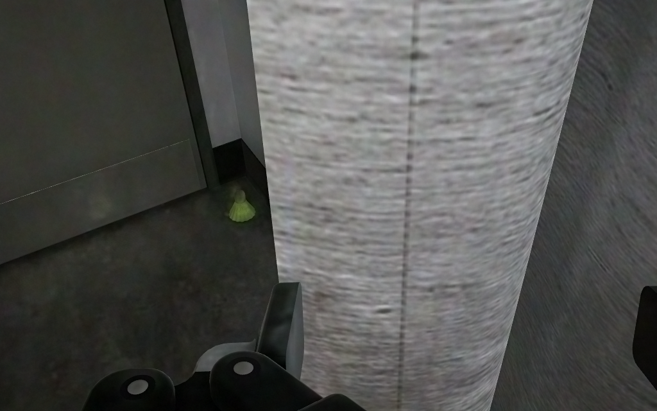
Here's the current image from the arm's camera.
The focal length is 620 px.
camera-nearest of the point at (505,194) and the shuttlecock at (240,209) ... The point at (505,194).
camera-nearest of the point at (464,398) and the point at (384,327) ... The point at (384,327).
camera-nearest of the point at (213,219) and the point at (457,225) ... The point at (457,225).
